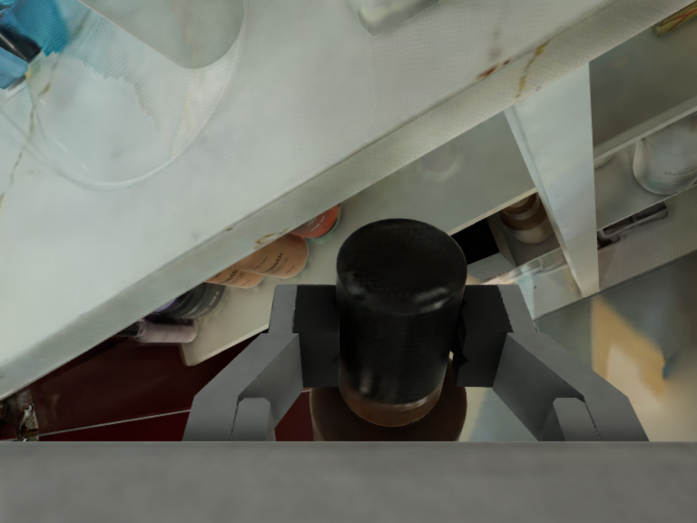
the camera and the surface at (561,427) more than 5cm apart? yes
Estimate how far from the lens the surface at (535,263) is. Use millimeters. 1151mm
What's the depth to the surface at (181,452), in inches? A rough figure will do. 3in
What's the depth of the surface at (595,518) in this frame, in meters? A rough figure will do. 0.07m
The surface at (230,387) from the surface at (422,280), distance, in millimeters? 41mm
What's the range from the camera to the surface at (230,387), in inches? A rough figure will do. 4in
